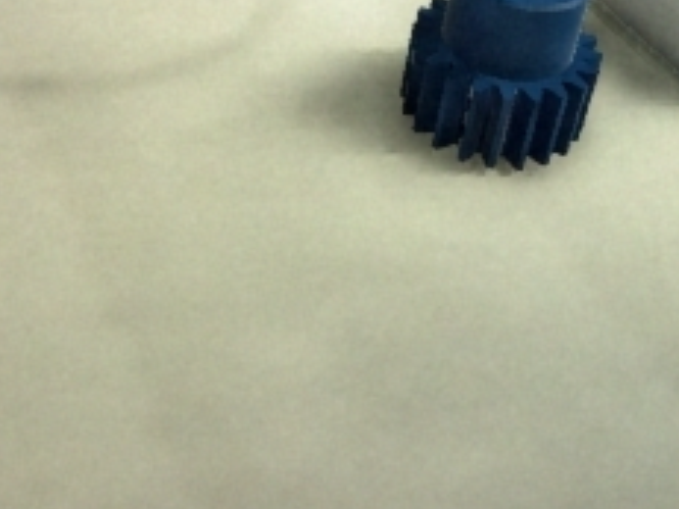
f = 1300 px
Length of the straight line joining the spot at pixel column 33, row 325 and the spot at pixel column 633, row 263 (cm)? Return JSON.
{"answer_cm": 6.2}
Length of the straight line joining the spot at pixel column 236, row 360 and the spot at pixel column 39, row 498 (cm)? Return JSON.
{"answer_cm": 2.2}
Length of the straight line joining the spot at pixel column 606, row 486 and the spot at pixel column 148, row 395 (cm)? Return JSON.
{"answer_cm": 4.3}
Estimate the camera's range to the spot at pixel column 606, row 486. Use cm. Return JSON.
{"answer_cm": 11.9}
